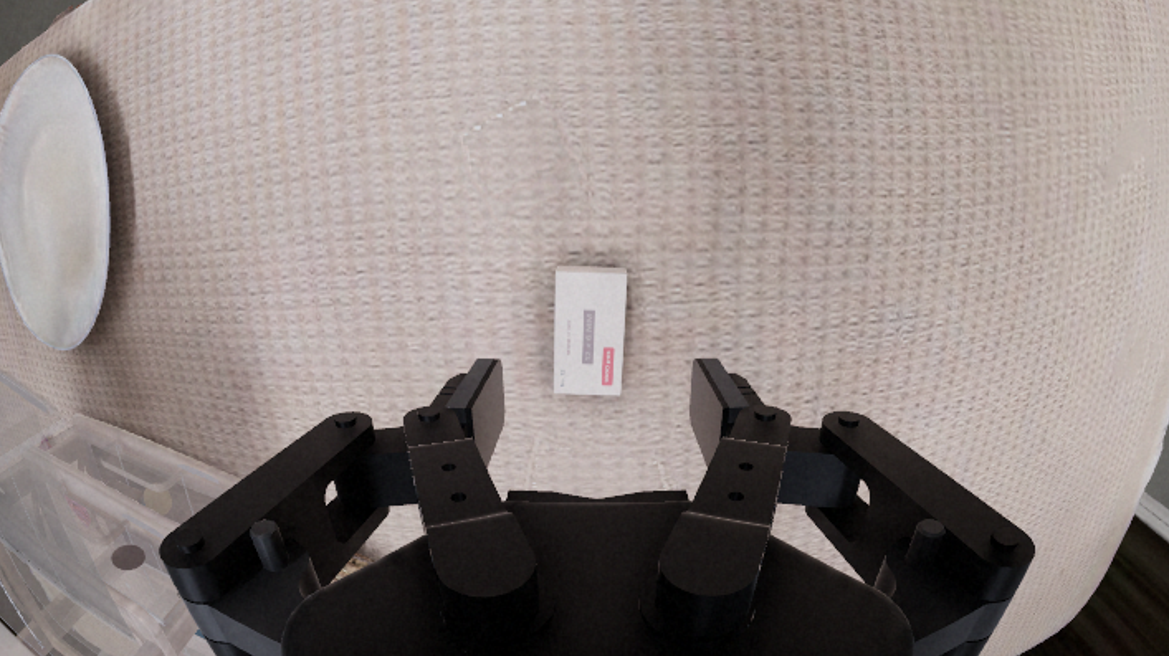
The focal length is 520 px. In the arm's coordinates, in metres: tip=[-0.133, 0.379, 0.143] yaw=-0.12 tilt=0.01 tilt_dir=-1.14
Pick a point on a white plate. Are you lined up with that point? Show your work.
White plate: pixel (52, 151)
Where the gripper would land: (595, 323)
Gap right in the image ≈ -0.378 m
Gap up in the image ≈ 0.106 m
Image right, in the arm's axes = (cos(yaw), sin(yaw)) = (cos(-0.12), sin(-0.12)) = (0.993, -0.120)
Image up, in the arm's axes = (-sin(yaw), cos(yaw)) = (0.120, 0.993)
Move = gap right · image right + gap up · image up = -0.378 · (0.993, -0.120) + 0.106 · (0.120, 0.993) = (-0.363, 0.151) m
Goal = tip + move = (-0.133, 0.379) + (-0.363, 0.151) = (-0.496, 0.530) m
Length of the move = √((-0.363)² + 0.151²) = 0.393 m
Lined up (within 0.02 m)? 0.393 ≥ 0.02, so no
